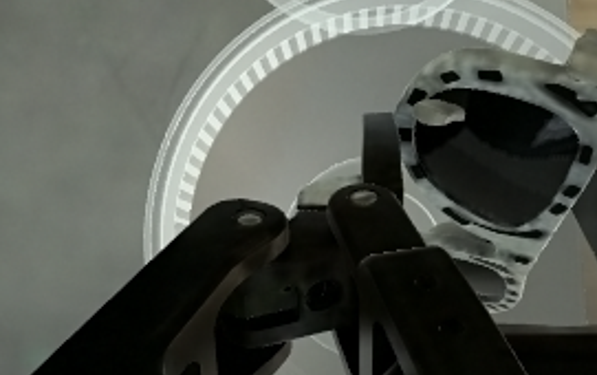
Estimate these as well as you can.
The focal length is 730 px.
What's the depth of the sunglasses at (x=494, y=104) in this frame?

Estimated at 0.141 m.

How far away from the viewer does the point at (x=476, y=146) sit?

About 0.149 m.

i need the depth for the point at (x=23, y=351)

About 0.295 m.

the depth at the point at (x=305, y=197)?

The depth is 0.133 m.

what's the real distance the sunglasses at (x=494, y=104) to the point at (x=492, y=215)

approx 0.035 m

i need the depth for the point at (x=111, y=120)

Approximately 0.306 m.

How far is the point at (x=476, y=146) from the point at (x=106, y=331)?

I'd say 0.085 m.

